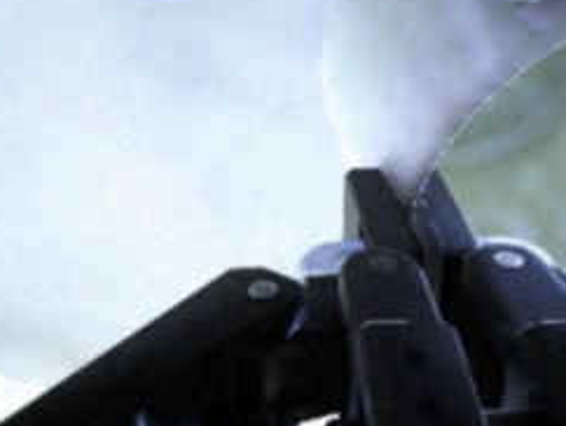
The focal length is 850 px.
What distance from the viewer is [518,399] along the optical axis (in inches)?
4.18

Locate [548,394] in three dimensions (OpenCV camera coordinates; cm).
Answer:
(3.0, 2.1, 9.7)

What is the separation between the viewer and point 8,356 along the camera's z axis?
352mm

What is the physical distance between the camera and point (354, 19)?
0.202 metres

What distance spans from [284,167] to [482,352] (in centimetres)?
19.4

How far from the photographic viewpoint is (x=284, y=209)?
12.90 inches

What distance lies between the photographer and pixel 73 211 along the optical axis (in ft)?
1.049

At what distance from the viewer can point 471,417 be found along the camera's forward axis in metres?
0.087

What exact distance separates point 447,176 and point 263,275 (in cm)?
13.9

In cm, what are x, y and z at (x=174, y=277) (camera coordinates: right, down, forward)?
(-4.4, 2.6, 34.3)

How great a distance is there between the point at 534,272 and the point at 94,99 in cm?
20.3

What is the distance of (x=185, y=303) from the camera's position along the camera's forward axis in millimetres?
115

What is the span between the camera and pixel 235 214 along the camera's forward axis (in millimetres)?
327

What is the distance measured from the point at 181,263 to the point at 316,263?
8.19 inches

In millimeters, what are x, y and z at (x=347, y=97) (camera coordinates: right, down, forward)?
(14, -25, 195)

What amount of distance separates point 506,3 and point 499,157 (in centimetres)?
10.6

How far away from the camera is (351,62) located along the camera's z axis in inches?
7.69
